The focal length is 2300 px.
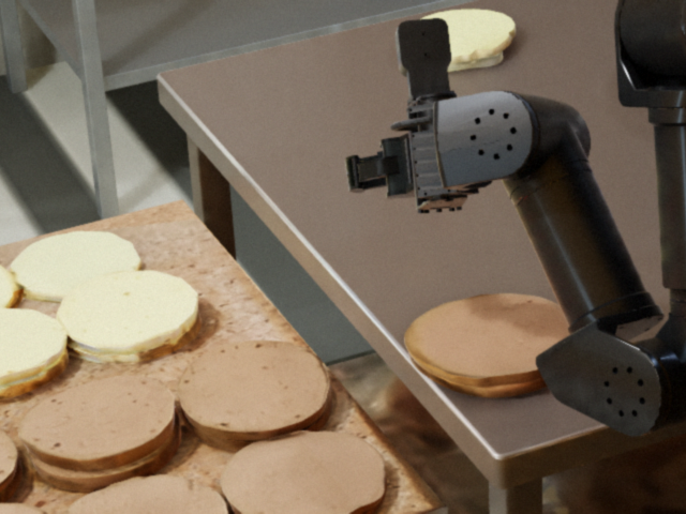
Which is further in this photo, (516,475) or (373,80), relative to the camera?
(373,80)

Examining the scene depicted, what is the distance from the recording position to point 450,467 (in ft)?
9.693

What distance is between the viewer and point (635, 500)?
113.10 inches

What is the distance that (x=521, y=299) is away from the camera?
7.632 ft

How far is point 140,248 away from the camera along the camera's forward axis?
2.685 m

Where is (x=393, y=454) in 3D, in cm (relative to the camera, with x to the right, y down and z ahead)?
(5.1, 19.8, 230.2)

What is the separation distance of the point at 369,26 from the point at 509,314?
0.765m

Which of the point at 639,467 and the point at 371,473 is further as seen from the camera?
the point at 639,467

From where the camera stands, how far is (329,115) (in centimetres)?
275.4

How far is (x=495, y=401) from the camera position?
221.2 cm

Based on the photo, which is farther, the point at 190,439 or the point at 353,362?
the point at 353,362

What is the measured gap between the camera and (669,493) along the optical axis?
2.882 m

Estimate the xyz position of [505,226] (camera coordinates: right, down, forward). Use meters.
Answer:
(0.177, -0.033, 2.502)

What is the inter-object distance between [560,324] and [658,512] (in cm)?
65.0

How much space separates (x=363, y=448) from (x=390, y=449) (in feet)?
0.122

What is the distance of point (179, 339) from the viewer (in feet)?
8.166

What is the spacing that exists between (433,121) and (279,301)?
84.08 inches
